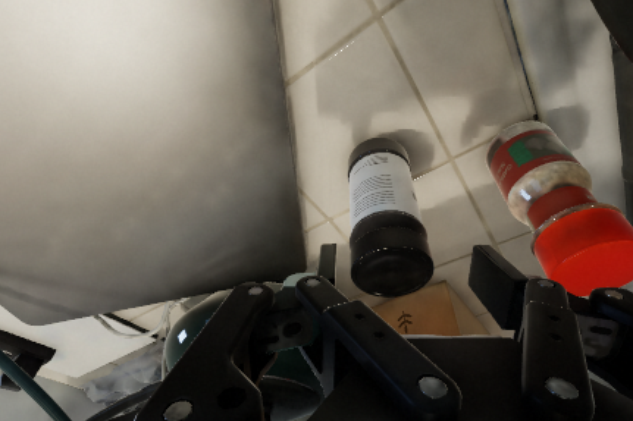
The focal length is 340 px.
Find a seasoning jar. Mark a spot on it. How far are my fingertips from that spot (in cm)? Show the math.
Where the fingertips would meet: at (401, 257), depth ≈ 16.8 cm
Seasoning jar: at (372, 185), depth ≈ 20.4 cm
Forward = object depth − fingertip depth = 20.4 − 16.8 = 3.6 cm
Right of the fingertips ≈ -1.0 cm
Down from the fingertips ≈ -4.1 cm
Total distance = √(forward² + right² + down²) = √(3.6² + (-1.0)² + (-4.1)²) = 5.5 cm
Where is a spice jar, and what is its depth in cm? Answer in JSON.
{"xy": [539, 159], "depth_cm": 20.0}
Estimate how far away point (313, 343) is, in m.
0.119
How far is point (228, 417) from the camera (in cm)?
6.6
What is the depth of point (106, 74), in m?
0.177
